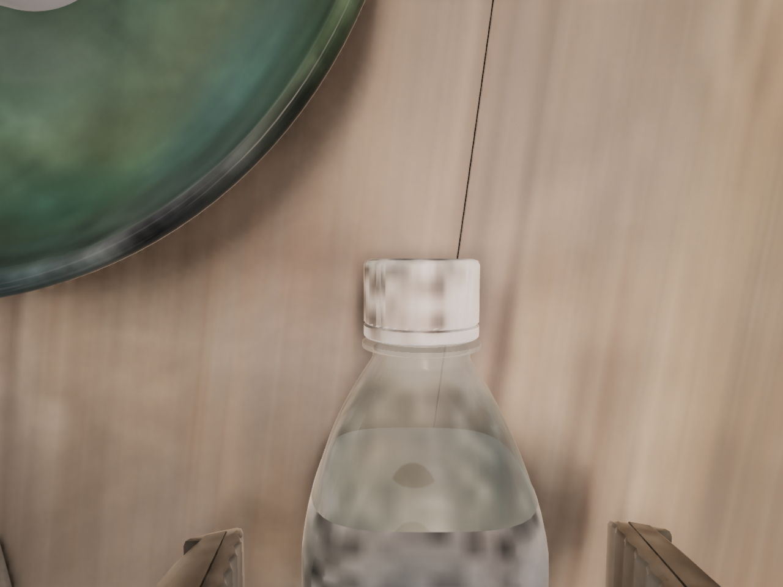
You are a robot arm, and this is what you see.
To line the gripper up with the spot at (96,581), it needs to move 11 cm to the left.
With respect to the gripper tips, the lateral displacement of the spot at (594,161) is 5 cm to the right.
The range from the camera to the spot at (84,524) is 14 cm.
I need to move sideways to line up with the spot at (84,524), and the move is 11 cm to the left.
